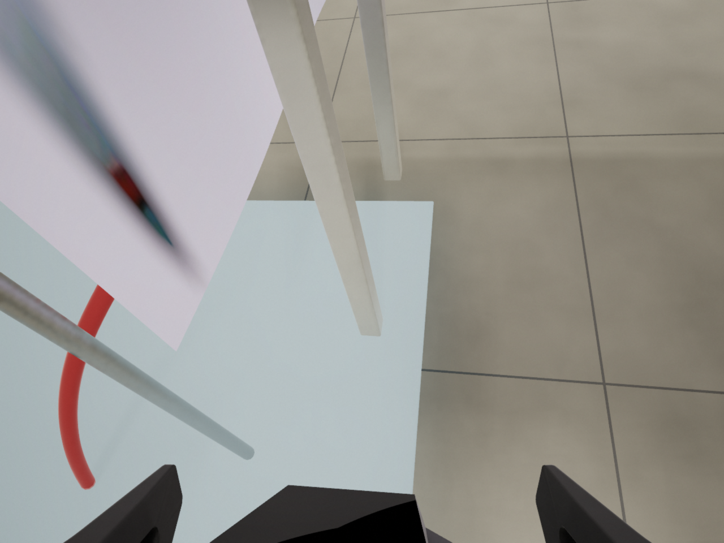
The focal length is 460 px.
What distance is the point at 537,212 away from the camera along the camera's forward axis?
97.1cm

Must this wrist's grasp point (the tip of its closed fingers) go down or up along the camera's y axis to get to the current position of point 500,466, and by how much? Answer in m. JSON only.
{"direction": "down", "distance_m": 0.243}

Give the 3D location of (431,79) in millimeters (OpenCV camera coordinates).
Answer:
(192, -531, 1276)

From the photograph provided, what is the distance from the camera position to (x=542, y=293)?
865 mm

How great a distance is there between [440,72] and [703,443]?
104.9 centimetres

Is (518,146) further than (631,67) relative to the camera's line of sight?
No

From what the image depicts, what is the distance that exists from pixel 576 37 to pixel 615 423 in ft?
3.52

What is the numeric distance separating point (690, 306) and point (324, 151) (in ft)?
2.35

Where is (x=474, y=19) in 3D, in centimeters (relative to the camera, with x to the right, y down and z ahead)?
(34.3, -77.0, 140.9)

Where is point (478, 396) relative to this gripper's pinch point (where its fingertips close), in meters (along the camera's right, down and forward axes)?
(0.198, 0.152, 0.649)

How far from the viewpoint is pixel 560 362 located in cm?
78.7

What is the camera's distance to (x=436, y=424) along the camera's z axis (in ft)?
2.50

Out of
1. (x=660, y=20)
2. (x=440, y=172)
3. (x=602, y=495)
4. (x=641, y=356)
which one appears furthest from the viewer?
(x=660, y=20)

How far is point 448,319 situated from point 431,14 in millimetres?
1086

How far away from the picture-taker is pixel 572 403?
0.75 meters

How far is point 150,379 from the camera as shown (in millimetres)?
505

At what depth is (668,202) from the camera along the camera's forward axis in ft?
3.07

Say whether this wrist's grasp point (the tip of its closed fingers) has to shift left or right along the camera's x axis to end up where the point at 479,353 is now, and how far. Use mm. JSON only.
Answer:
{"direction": "right", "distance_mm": 210}

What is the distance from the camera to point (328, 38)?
57.92 inches

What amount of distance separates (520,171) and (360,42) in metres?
0.72

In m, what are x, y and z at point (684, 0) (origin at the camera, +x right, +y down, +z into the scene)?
(0.912, -0.768, 1.306)

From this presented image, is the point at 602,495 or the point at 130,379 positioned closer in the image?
the point at 130,379

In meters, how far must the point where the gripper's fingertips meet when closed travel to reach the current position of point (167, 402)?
0.48

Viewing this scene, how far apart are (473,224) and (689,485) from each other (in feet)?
1.85

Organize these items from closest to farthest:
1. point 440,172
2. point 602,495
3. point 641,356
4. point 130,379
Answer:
point 130,379 < point 602,495 < point 641,356 < point 440,172

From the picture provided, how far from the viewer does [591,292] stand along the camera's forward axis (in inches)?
33.51

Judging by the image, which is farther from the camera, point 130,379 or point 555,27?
point 555,27
